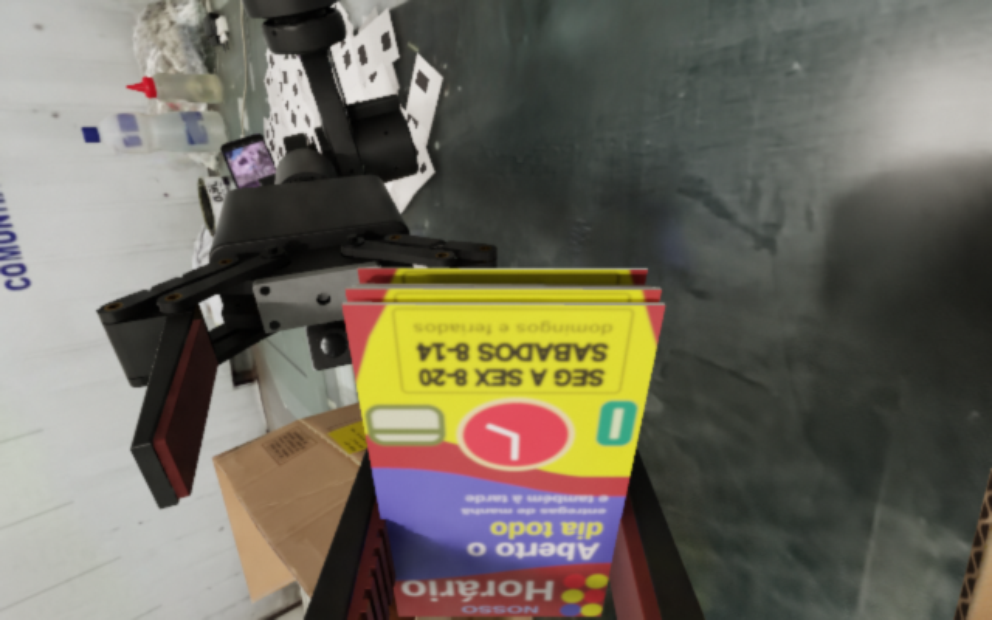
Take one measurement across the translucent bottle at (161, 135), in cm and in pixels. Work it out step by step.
Real size ~ 7.2 cm
Opposite edges: (161, 113), (161, 151)
Size in pixels = 151 - 113 = 38 px
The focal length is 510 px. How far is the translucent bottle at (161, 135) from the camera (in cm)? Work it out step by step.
Distance from the camera = focal length * real size / size in pixels = 510 * 7.2 / 38 = 96.6 cm
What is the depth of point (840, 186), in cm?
27.4
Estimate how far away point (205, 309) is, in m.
1.12
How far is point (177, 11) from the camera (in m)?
1.01
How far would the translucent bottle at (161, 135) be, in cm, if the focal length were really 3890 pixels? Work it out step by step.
Distance from the camera = focal length * real size / size in pixels = 3890 * 7.2 / 38 = 737.1 cm
